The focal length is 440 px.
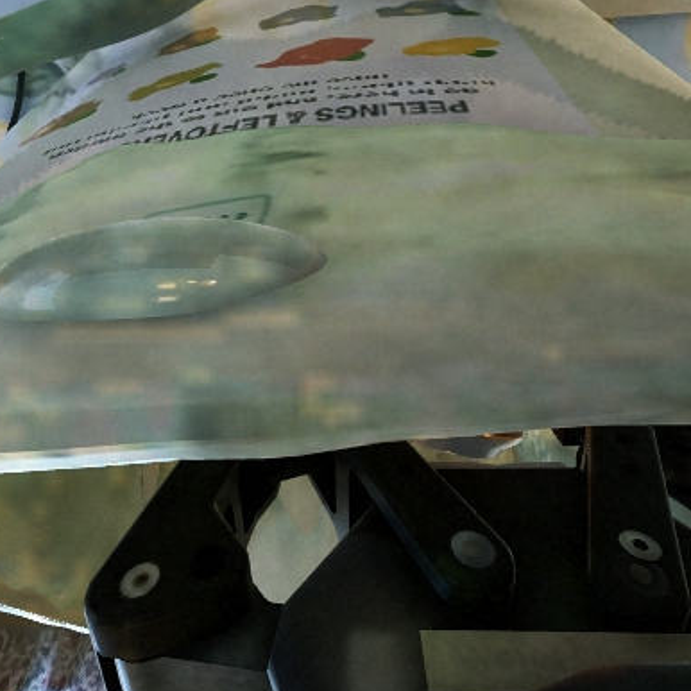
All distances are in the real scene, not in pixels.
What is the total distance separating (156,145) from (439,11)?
0.09m

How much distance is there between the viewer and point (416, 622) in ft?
0.23

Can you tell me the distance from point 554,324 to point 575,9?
0.470 feet

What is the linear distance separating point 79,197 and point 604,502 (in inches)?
3.99

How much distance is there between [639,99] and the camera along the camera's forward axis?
86 mm

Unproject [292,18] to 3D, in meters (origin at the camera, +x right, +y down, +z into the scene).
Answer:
(-0.015, -0.095, 0.115)

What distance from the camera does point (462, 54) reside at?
0.09 meters

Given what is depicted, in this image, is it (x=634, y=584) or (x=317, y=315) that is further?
(x=634, y=584)

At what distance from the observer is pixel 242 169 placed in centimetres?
6.4

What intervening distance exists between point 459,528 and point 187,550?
44 mm

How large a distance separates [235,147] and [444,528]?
2.76 inches

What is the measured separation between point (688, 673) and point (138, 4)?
0.555 feet

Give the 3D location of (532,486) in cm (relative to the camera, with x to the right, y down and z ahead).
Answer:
(3.7, 2.6, 9.2)

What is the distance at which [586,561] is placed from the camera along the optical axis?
7.7 centimetres

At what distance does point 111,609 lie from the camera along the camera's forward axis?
0.229 ft

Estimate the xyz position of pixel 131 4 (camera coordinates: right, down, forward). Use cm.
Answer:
(-6.2, -9.9, 11.4)

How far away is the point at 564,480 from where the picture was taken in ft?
0.31

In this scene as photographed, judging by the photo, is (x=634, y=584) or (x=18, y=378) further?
(x=634, y=584)

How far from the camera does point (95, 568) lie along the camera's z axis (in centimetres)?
19.5

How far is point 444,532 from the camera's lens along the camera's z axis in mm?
74
